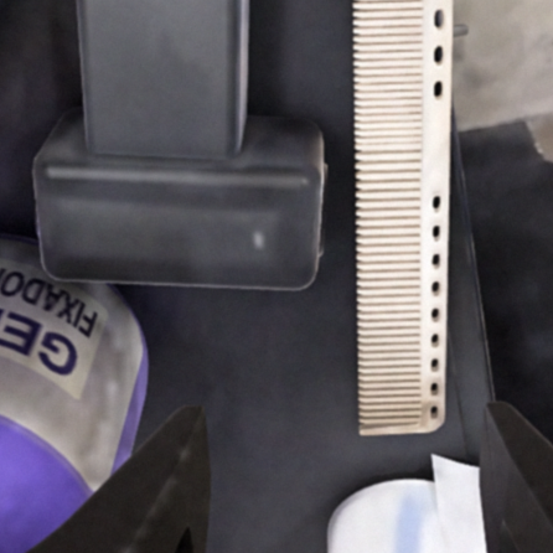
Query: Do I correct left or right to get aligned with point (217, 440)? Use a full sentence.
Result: For alignment with point (217, 440), the direction of travel is left.
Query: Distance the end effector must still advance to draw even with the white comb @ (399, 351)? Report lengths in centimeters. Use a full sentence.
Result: Along the tool axis, the white comb @ (399, 351) sits beyond the tool tip by 14.2 cm.
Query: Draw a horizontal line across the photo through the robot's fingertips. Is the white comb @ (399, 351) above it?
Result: Yes.
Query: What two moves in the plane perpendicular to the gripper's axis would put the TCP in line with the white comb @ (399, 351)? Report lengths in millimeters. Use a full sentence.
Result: The in-plane displacement from the gripper axis to the white comb @ (399, 351) amounts to 18 mm right and 95 mm down.
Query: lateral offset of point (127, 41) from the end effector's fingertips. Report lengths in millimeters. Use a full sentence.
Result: The left/right gap between the gripper fingers and point (127, 41) measures 49 mm left.
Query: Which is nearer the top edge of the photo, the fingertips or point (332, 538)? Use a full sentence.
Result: The fingertips are closer to the top edge than point (332, 538).
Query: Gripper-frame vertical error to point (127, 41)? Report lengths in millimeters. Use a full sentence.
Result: The gripper's vertical error to point (127, 41), expressed in its own frame, is 19 mm up.
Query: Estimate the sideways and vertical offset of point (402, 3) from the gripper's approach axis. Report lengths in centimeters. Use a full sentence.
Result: Aligning the claw with point (402, 3) in the gripper's frame takes 1.6 cm right and 2.0 cm up.
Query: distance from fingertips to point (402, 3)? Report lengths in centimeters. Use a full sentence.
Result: From the fingertips, the distance to point (402, 3) comes to 14.0 cm.
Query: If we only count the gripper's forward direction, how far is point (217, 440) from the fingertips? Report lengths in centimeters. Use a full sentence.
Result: Only counting the approach direction, point (217, 440) is forward of the fingertip plane by 14.6 cm.
